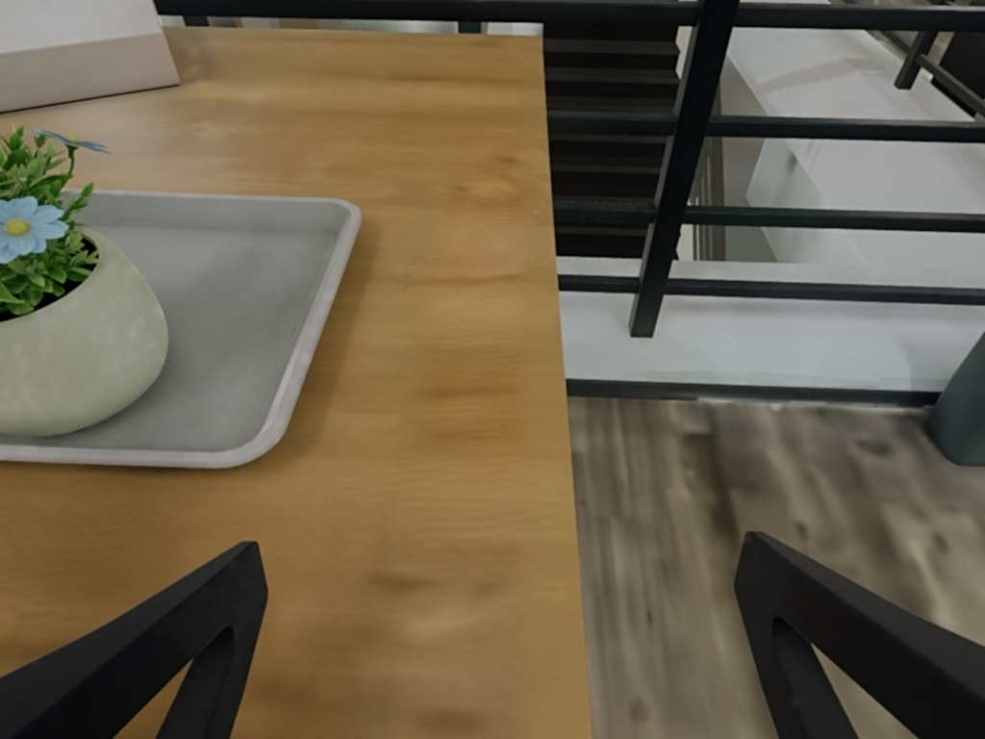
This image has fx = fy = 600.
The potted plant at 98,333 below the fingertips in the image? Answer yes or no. No.
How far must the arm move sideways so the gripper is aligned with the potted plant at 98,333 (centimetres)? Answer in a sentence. The left/right gap between the gripper fingers and the potted plant at 98,333 measures 21.3cm left.
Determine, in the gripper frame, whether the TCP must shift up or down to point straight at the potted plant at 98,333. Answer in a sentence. To aim directly at the potted plant at 98,333, the end effector must shift, in its own frame, down.
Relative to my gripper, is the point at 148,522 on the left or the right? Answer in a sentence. To center on the point at 148,522, the arm must translate left.
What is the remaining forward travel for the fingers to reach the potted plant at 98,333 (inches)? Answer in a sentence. For the fingertips to be even with the potted plant at 98,333, the arm must advance 8.4in.
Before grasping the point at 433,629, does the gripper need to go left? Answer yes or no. Yes
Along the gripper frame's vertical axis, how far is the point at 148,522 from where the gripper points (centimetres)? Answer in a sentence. The gripper's vertical error to the point at 148,522, expressed in its own frame, is 12.6cm down.
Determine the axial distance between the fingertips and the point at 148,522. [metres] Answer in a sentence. In the pointing direction, the distance still to close between the jaws and the point at 148,522 is 0.164m.
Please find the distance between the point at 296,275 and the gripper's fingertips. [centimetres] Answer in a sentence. Right now, the point at 296,275 is 39.2cm from the gripper tips.
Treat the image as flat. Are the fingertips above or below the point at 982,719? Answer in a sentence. The fingertips appear above the point at 982,719 in the image.
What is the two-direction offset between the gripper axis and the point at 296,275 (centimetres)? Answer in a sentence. To center the point at 296,275 on the tool axis, the gripper moves 15.0cm left and 5.0cm down.
